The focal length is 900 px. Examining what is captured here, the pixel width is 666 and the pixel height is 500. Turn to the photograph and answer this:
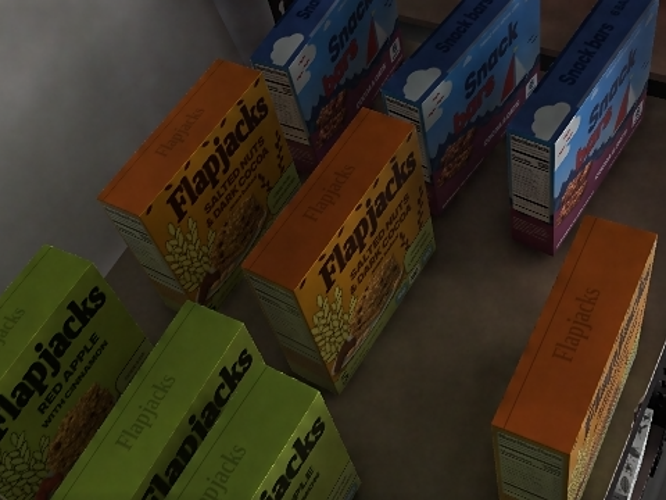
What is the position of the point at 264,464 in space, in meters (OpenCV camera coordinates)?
(-0.038, 0.119, 0.497)

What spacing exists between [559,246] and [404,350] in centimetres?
15.2

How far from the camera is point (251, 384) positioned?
0.526 m

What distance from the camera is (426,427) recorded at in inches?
25.70

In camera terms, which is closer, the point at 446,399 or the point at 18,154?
the point at 446,399

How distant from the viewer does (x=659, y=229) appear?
0.709 metres

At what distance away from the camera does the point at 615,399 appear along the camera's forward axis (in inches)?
23.79

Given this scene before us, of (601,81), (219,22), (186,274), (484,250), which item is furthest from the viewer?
(219,22)

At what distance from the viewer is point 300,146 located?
77.8cm

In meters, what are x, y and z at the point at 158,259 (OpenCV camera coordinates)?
(-0.129, 0.007, 0.664)

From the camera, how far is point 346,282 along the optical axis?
2.015 feet

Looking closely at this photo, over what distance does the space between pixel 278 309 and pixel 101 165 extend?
11.88 inches

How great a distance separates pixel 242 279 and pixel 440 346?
0.593 feet

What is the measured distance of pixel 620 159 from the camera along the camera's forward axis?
0.755 meters

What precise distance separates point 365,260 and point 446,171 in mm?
140

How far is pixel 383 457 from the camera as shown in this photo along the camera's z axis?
2.119 feet

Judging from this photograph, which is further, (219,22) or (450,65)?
(219,22)
